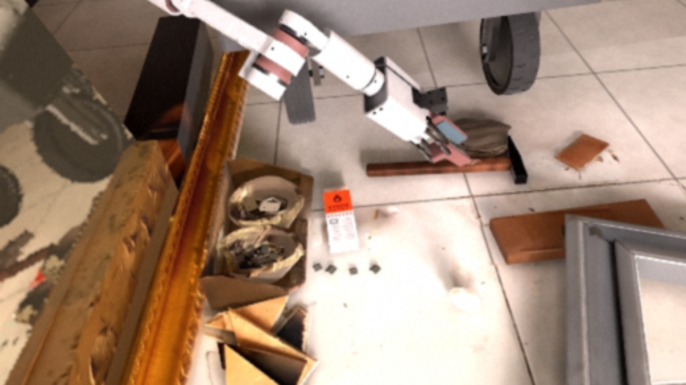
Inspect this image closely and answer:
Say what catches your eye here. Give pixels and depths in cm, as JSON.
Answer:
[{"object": "hammer", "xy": [408, 169], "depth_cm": 79.4}, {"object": "round container", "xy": [260, 189], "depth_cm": 76.3}]

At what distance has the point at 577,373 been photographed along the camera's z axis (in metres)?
0.516

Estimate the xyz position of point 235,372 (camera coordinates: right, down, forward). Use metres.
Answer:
(-0.119, 0.199, 0.577)

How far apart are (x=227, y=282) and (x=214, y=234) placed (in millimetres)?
82

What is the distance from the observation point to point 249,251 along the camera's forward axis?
0.685 meters

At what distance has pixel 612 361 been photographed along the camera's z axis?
518 millimetres

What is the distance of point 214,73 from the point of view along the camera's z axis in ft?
3.592

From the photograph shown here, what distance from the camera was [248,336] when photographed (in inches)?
24.09

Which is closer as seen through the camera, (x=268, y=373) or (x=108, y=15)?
(x=268, y=373)

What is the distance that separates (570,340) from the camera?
21.42 inches

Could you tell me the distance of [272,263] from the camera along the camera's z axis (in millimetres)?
663

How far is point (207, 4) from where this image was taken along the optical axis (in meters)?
0.593

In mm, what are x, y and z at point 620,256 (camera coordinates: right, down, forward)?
(322, 74, 592)

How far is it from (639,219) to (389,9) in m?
0.438

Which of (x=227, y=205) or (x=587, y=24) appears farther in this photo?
(x=587, y=24)

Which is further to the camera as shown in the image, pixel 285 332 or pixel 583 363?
pixel 285 332

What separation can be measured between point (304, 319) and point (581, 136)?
0.540 metres

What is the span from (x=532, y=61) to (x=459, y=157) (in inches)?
8.30
